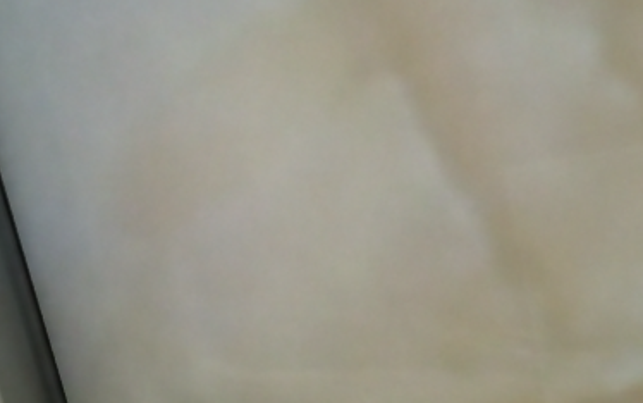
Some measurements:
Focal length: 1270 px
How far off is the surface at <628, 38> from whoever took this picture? 37.0 cm
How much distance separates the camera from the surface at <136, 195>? 41.4 cm
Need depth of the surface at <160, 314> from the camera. 42.8 cm
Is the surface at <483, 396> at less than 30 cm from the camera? No
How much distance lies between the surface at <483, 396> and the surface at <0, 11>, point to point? 19.6 cm
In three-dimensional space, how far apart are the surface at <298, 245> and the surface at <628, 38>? 12.3 cm
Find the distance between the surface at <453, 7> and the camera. 37.6 cm
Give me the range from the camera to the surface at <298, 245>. 41.1 cm
